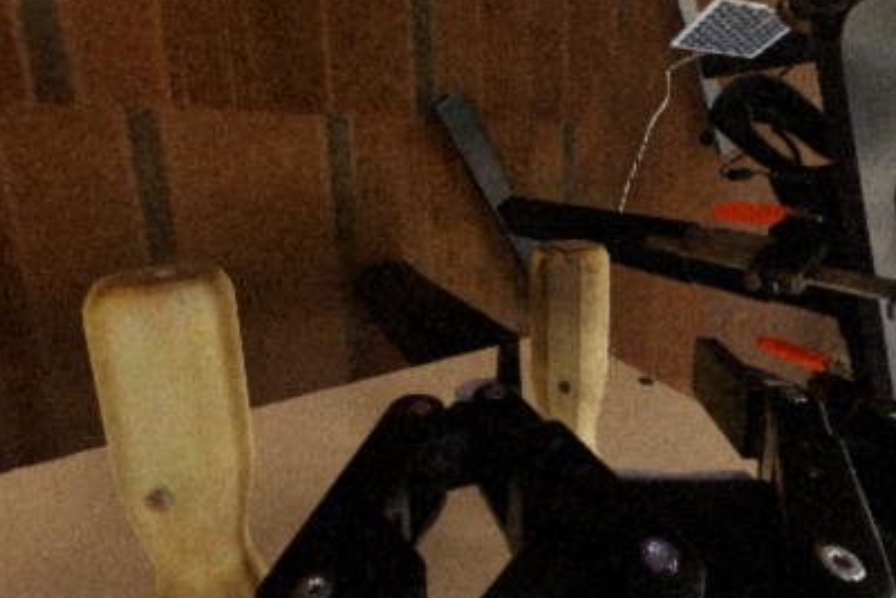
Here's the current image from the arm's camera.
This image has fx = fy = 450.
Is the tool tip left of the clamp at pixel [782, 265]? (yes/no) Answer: yes
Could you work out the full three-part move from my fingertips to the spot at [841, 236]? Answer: 0.245m right / 0.006m up / 0.220m forward
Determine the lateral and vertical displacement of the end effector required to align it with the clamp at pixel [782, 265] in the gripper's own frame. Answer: 0.197m right / 0.019m down
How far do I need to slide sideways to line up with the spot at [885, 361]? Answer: 0.285m right
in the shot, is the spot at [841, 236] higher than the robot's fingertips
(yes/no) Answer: yes
